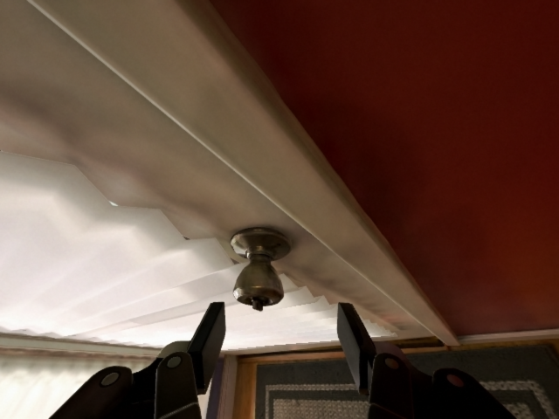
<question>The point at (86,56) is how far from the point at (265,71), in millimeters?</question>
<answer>Around 82 mm, point to point.</answer>
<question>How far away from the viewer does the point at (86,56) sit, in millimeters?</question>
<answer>Roughly 97 mm.</answer>
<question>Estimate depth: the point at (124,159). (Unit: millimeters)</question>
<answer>About 141 mm from the camera.</answer>
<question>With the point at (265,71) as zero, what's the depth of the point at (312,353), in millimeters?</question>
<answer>by 887 mm</answer>
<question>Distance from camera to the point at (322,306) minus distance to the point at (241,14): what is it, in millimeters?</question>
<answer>270 mm more distance.</answer>
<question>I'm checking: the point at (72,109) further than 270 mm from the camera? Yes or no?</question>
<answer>no</answer>
